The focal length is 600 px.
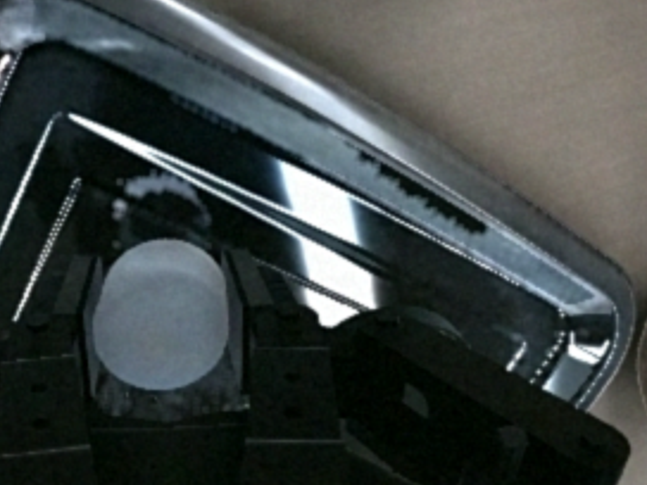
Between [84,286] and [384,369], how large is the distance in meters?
0.067

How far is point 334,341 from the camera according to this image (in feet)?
0.390

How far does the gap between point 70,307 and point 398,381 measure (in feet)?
0.222

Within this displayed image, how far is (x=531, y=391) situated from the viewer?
9.5cm

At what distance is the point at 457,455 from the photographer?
97mm

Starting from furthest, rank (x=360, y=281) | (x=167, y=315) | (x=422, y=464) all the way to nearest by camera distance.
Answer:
(x=360, y=281) → (x=167, y=315) → (x=422, y=464)

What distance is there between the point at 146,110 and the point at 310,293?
0.246ft

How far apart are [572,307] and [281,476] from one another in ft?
0.597

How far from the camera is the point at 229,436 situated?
0.082 meters

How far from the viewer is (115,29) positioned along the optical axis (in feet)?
0.444

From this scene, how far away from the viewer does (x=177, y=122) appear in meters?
0.158

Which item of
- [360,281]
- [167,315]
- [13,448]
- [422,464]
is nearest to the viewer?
[13,448]

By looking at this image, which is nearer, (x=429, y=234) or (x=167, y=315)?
(x=167, y=315)

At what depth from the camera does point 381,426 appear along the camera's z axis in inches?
4.58

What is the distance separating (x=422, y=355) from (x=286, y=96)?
0.249 feet

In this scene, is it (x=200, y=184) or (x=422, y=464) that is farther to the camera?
(x=200, y=184)

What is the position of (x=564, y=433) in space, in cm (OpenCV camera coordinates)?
(3.7, 2.8, 8.4)

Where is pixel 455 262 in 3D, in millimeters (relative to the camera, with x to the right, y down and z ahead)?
(44, 7, 198)

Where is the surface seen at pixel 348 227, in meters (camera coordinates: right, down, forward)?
(0.008, -0.005, 0.183)

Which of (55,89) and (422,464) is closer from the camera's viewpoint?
(422,464)

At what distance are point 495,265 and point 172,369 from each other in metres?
0.116

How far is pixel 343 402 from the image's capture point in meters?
0.116

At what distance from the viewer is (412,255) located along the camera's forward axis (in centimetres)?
19.3
